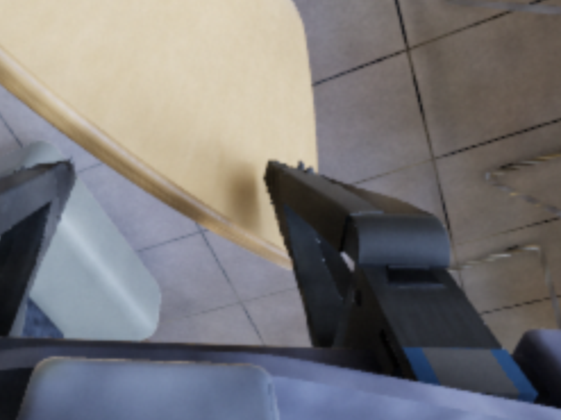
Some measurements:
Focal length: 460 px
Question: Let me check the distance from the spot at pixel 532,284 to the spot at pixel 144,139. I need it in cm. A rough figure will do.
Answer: 158

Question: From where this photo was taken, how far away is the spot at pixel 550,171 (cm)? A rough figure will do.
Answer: 127

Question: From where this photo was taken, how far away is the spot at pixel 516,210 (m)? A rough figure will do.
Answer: 1.33

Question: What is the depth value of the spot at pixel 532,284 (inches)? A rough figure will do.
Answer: 60

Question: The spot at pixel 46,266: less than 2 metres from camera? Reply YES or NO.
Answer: YES

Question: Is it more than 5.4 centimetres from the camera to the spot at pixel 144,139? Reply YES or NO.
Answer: YES

